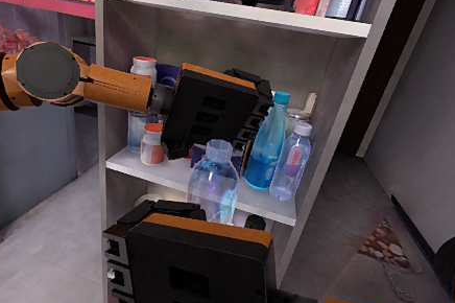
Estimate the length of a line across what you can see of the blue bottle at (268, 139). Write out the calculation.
Physical size ≈ 19.8 cm
Edge pixels: (255, 188), (279, 104)
Size in pixels = √((279 − 255)² + (188 − 104)²) = 87 px
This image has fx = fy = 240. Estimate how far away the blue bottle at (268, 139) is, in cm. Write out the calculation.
Depth = focal length × physical size / size in pixels = 240 × 19.8 / 87 = 54.6 cm
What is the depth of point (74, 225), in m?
1.430
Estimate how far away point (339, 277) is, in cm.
138.2
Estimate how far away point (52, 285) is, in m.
1.112
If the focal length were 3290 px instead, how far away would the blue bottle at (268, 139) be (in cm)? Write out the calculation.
Depth = focal length × physical size / size in pixels = 3290 × 19.8 / 87 = 748.8 cm
